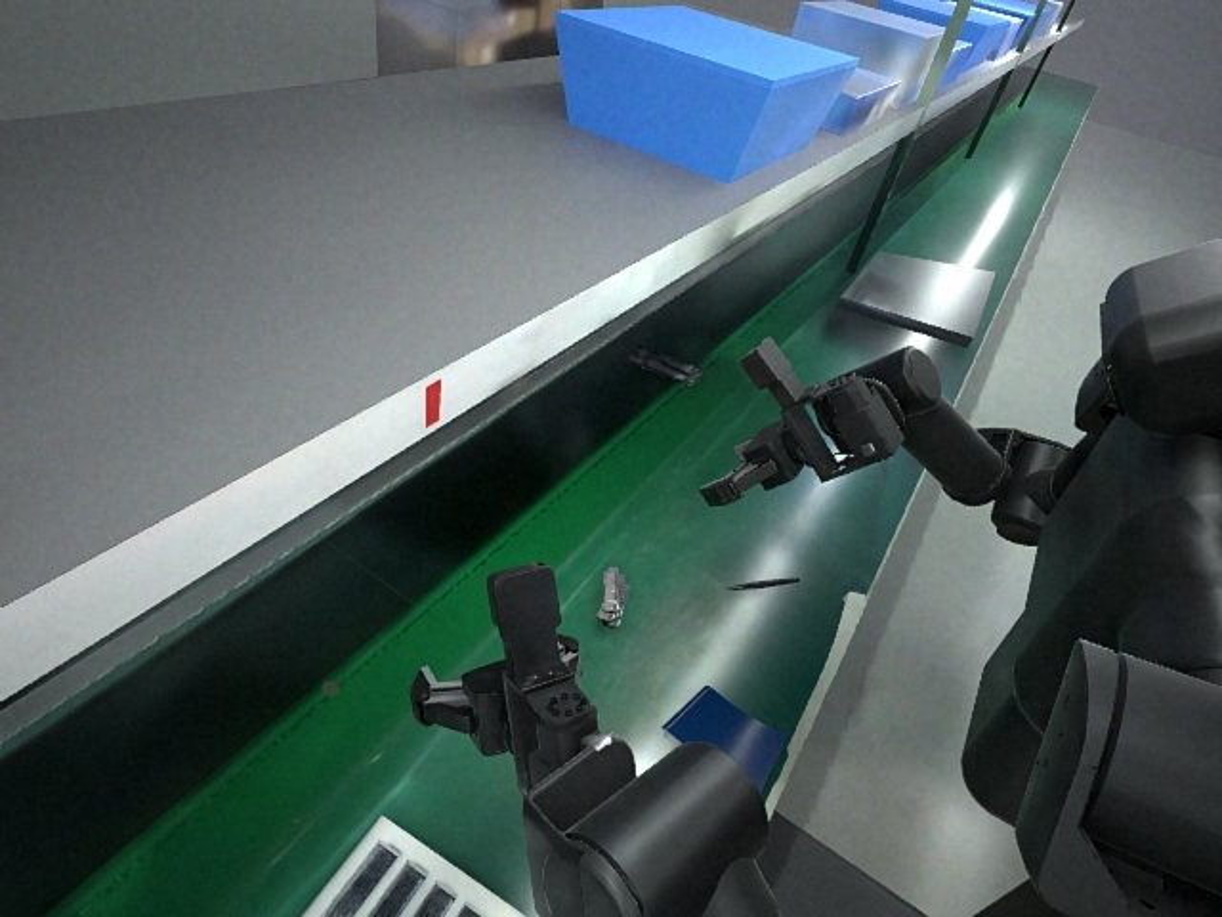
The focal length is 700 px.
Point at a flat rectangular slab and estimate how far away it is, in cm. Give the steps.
Location: (938, 293)
Edges: (859, 273), (983, 310)
Size in pixels = √((983 - 859)² + (310 - 273)²) = 129 px
Real size ≈ 34.1 cm
Depth = focal length × real size / size in pixels = 700 × 34.1 / 129 = 185.0 cm
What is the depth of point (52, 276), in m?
0.542
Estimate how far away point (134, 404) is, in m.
0.451
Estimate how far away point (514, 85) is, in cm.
120.4
